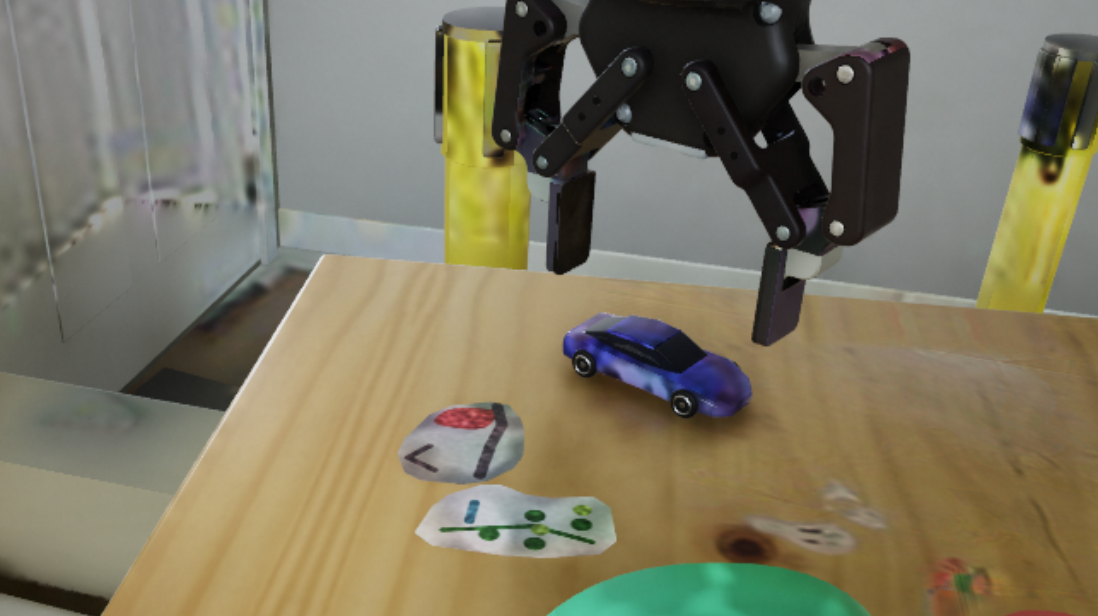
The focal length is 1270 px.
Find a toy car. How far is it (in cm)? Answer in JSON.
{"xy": [668, 374], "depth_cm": 47.5}
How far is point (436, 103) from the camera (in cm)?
91.8
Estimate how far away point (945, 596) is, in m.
0.386
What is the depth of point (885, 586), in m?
0.390
